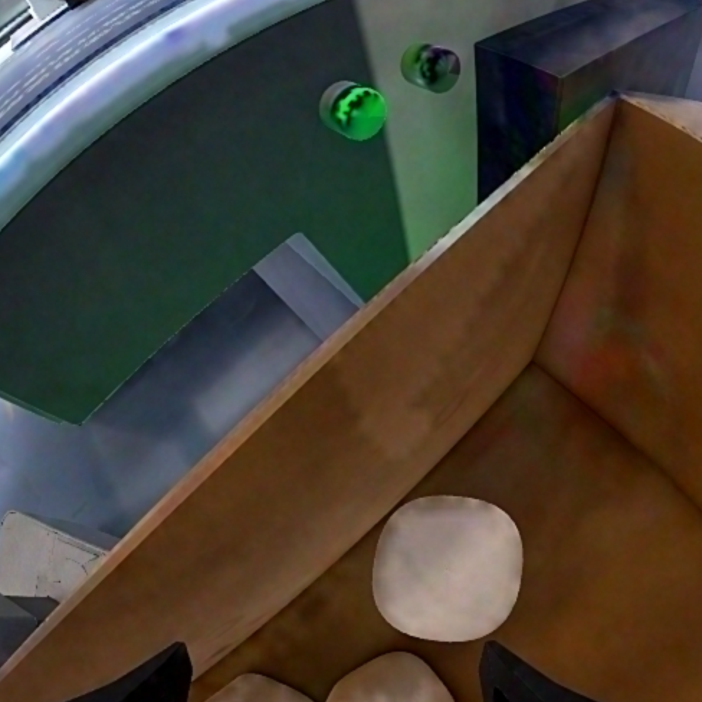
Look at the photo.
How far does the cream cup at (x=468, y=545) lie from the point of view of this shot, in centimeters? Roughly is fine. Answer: 22 cm.
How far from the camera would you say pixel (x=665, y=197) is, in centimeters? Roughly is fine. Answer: 18 cm.
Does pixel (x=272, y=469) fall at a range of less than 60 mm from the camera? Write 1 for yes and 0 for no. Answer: 0
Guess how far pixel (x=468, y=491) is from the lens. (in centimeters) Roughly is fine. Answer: 39 cm.
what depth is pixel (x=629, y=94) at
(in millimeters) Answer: 164 mm.
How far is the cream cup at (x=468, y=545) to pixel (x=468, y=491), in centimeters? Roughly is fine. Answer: 18 cm.
